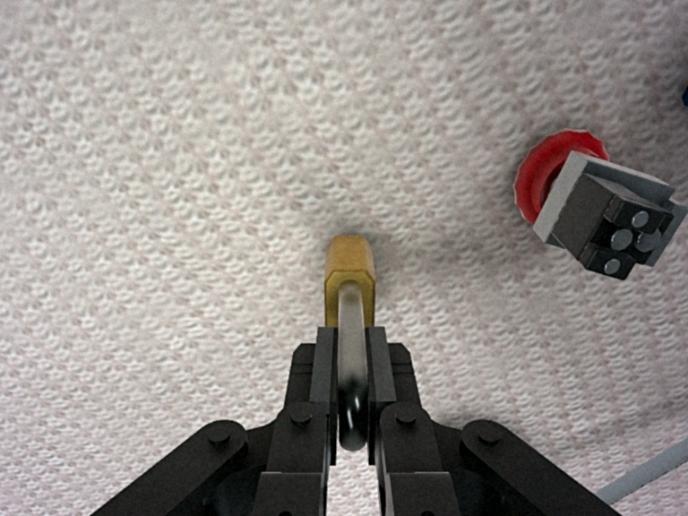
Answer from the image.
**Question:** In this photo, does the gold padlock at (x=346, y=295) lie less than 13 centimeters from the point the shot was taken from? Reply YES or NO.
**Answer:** NO.

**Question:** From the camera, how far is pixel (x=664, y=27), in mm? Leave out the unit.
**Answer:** 176

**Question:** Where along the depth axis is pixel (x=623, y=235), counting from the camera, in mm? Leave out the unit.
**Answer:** 138

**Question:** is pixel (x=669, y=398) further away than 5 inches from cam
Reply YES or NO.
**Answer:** YES.

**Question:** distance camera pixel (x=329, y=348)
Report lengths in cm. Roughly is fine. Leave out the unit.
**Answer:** 15

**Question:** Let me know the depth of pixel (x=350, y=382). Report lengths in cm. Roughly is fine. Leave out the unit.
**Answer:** 13

